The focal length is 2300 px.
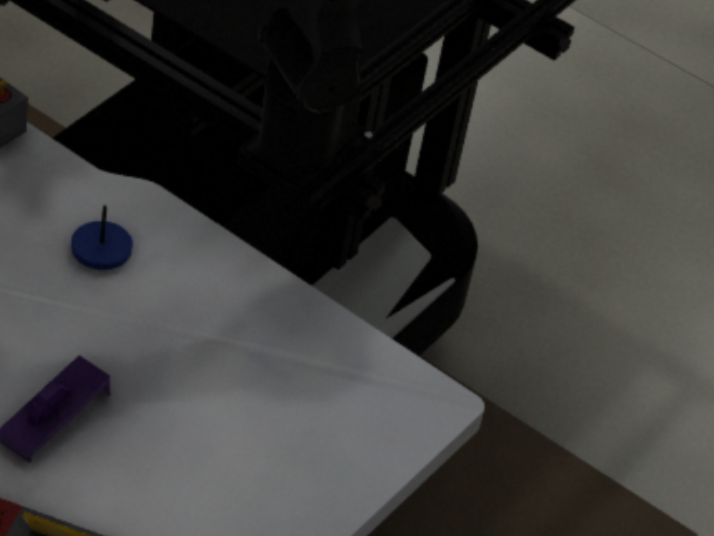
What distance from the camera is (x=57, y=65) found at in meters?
3.328

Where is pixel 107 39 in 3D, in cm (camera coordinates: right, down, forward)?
(-25.2, -23.1, 231.0)

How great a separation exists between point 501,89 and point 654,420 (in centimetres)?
65.5

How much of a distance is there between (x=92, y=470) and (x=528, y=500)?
1060 mm

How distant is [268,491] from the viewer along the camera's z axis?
192.2cm

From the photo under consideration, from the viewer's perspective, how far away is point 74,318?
2029 mm

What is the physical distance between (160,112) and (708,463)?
850 mm

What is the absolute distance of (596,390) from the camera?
3021 mm

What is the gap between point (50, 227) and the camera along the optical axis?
6.906ft

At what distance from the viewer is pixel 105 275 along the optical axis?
2.072 m

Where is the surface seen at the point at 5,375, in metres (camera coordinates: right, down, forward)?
(-0.302, 0.092, 1.972)

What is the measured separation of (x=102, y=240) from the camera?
2.084m

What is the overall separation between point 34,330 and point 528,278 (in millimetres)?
1251

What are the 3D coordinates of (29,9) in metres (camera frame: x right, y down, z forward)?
(-0.338, -0.267, 2.363)

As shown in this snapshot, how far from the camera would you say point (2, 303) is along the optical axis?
2030mm

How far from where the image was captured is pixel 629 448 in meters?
2.957

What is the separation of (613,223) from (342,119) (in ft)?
3.852
